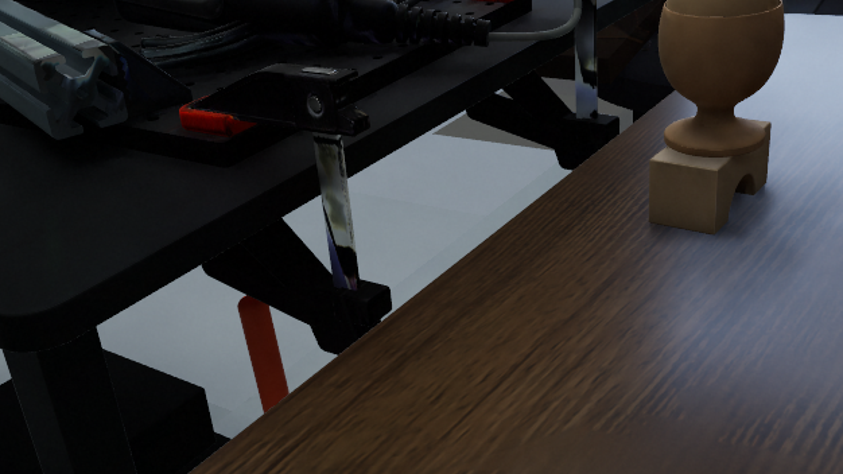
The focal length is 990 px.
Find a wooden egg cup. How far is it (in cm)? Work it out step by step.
Position in the image: (718, 58)
Edge pixels: (721, 17), (724, 157)
Apparent size = √((724 - 721)² + (157 - 17)²) = 140 px
Physical size ≈ 5.7 cm
Depth = focal length · physical size / apparent size = 990 · 5.7 / 140 = 40.3 cm
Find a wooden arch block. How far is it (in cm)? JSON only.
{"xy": [702, 194], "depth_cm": 40.2}
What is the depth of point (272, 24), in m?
0.58
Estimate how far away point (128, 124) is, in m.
0.50
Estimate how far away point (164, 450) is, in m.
1.24
